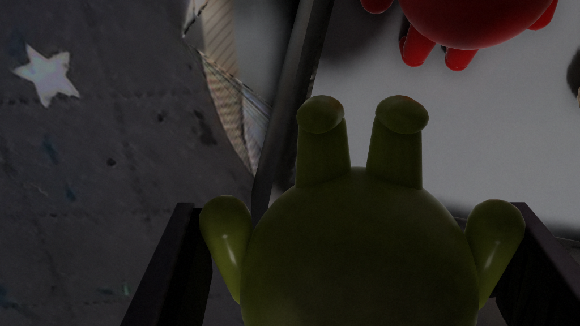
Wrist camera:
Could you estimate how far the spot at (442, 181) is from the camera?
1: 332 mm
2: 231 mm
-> 2: 231 mm
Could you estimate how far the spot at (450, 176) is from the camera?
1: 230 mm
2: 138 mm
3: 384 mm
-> 1: 230 mm
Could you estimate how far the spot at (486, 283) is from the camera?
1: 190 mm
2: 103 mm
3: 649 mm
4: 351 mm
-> 2: 103 mm
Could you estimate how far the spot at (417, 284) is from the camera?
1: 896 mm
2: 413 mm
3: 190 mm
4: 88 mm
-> 4: 88 mm
